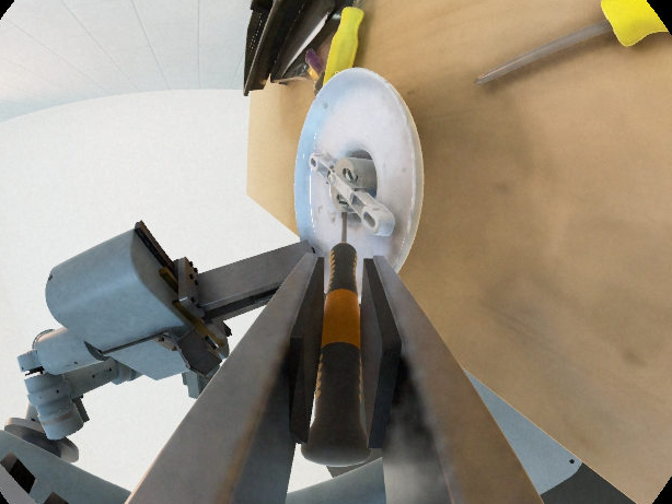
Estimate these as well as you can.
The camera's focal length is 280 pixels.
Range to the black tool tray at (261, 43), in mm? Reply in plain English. The depth of the black tool tray at (261, 43) is 267 mm.
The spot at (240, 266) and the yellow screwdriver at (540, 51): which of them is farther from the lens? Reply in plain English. Looking at the spot at (240, 266) and the yellow screwdriver at (540, 51), the one further back is the spot at (240, 266).
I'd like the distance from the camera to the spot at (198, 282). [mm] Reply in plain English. Judging by eye, the spot at (198, 282) is 186 mm from the camera.
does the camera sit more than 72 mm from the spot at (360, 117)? yep
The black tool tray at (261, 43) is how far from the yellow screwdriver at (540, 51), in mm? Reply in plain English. The straight-line distance between the yellow screwdriver at (540, 51) and the black tool tray at (261, 43) is 313 mm.
